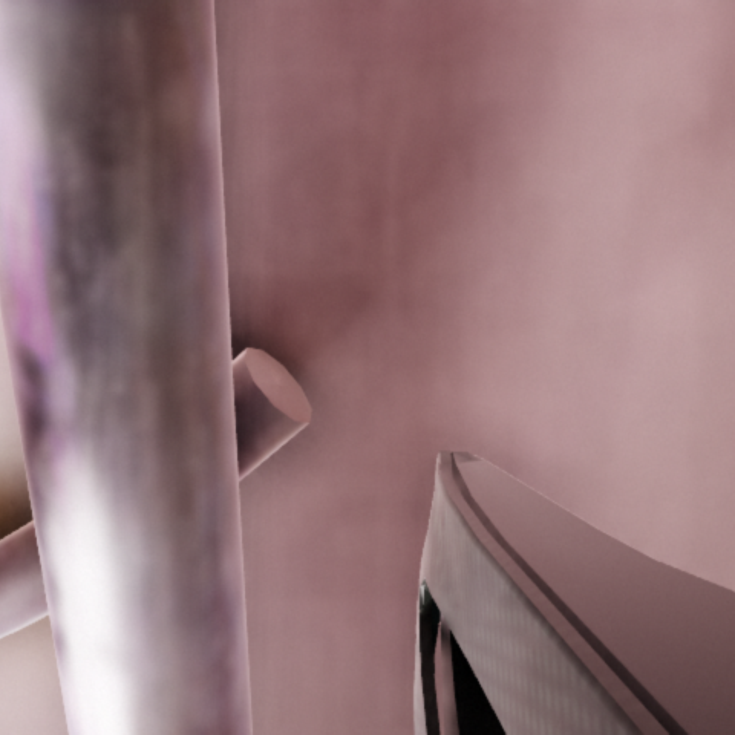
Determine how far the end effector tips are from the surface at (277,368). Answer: 2.3 cm
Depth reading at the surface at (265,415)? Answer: 10.7 cm
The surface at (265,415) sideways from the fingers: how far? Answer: right by 0.7 cm
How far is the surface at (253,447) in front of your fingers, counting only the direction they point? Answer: 1.3 cm
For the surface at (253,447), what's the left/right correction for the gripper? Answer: right by 0.6 cm
